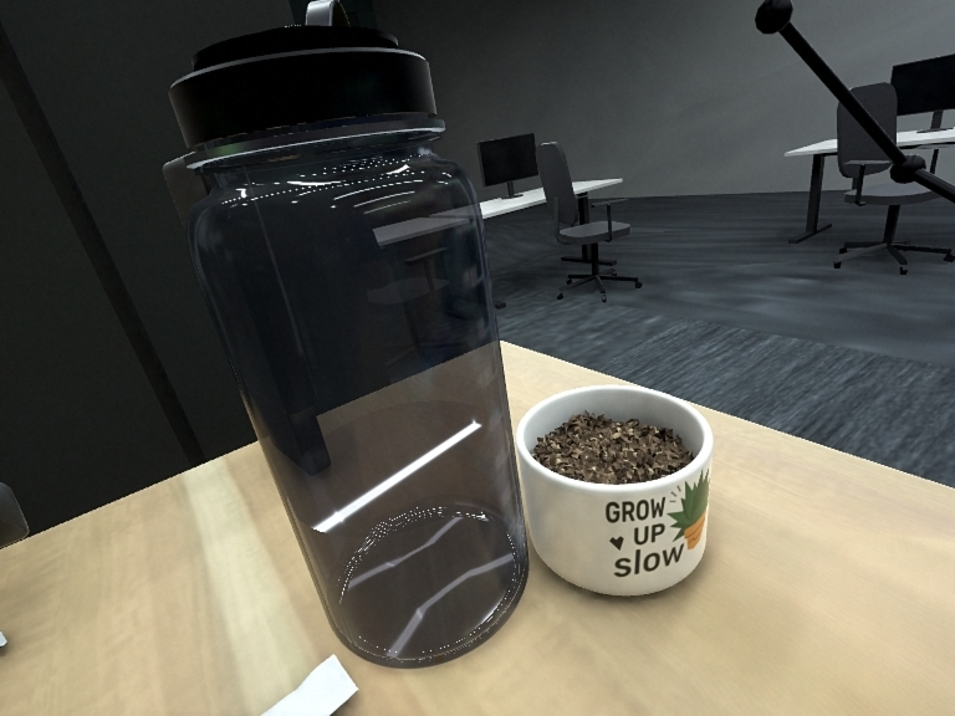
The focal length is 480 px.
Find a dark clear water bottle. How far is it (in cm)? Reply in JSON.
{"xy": [353, 454], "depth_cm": 13.5}
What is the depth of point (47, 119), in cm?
57.7
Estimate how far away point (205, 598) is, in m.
0.22
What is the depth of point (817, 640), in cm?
16.5
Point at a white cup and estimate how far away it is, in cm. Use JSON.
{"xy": [613, 521], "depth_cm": 17.2}
